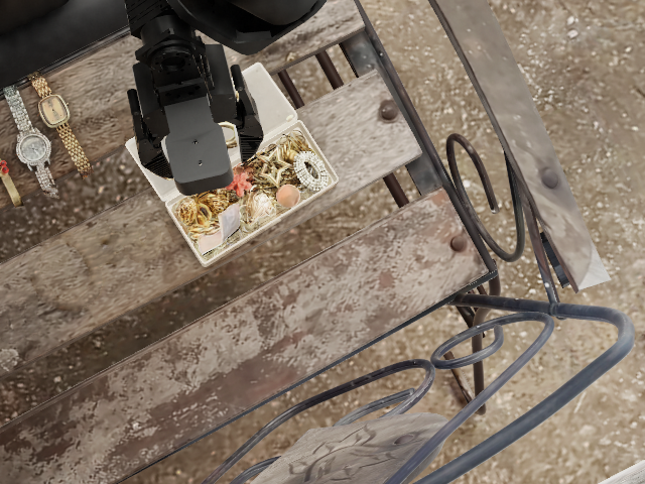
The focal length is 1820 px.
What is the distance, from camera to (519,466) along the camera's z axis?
220.4cm

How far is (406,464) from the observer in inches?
51.89

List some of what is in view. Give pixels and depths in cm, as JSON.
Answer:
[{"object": "gold star charm", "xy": [268, 176], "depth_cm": 173.4}, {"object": "silver watch", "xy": [31, 150], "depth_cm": 173.4}, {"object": "white plastic jewellery box", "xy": [268, 103], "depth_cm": 174.7}, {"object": "shell earring", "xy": [266, 203], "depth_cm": 173.5}, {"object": "coral flower charm", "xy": [238, 179], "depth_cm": 172.7}, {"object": "gold watch", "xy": [55, 104], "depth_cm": 174.4}]

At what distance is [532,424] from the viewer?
4.165ft

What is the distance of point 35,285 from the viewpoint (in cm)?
172.2

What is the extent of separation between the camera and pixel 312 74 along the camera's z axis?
2.243 meters

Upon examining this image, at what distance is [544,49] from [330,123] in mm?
592

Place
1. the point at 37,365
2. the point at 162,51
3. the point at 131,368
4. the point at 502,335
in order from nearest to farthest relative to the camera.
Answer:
the point at 162,51 → the point at 502,335 → the point at 131,368 → the point at 37,365

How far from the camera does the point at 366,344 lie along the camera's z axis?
5.762 ft

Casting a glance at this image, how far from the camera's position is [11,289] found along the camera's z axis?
5.643 feet

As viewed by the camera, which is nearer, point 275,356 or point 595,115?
point 275,356

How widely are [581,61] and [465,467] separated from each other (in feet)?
3.668

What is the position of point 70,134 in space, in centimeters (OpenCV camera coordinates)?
(-24.2, -10.3, 174.2)

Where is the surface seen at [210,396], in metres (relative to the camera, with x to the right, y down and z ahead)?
(-0.106, 0.146, 1.716)

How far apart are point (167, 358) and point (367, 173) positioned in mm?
261

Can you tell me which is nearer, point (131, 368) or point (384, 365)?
point (131, 368)

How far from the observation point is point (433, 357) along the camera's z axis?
5.155ft

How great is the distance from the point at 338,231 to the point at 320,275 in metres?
0.486
